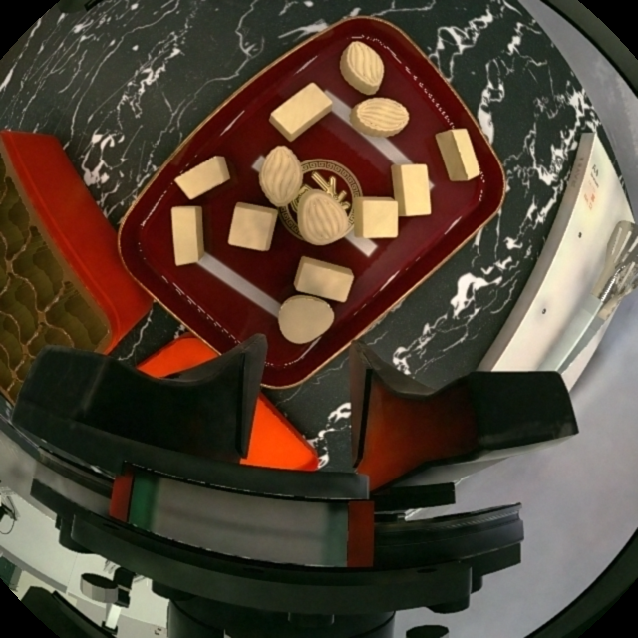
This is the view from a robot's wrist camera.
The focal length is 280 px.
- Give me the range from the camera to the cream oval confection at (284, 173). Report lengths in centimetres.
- Its depth is about 14.6 centimetres.
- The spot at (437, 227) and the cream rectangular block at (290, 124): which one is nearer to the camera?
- The cream rectangular block at (290, 124) is nearer the lens.
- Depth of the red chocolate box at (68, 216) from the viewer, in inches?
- Its depth is about 4.6 inches.
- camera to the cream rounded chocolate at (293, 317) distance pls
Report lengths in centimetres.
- That's 18.3 centimetres.
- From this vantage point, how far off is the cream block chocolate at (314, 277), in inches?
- 6.9 inches or so.
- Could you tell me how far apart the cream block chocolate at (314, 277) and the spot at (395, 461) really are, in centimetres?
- Approximately 13.0 centimetres.
